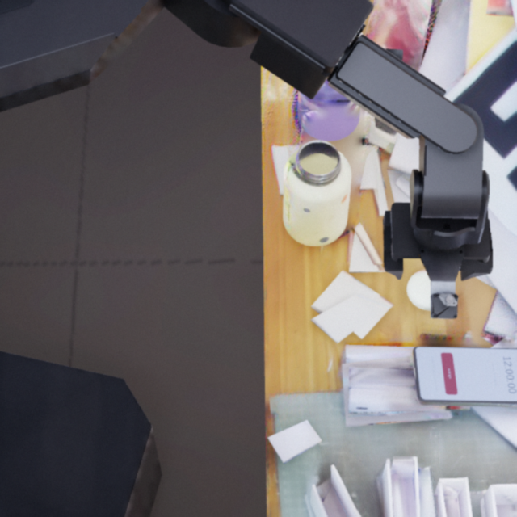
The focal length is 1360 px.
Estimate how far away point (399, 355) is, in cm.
150.4
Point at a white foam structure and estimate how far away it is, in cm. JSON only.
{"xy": [400, 471], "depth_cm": 143.1}
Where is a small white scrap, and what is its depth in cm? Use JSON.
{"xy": [369, 177], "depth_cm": 162.1}
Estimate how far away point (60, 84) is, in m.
1.29
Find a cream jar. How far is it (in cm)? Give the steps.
Position in the image: (305, 181)
Opposite edges: (283, 192), (349, 193)
Size in the image = sqrt((349 - 283)**2 + (193 - 192)**2) = 66 px
True size ~ 7.4 cm
Depth = focal length * true size / size in the image = 1360 * 7.4 / 66 = 152.5 cm
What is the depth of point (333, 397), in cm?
148.6
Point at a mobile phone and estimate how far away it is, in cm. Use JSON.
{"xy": [495, 377], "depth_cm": 146.9}
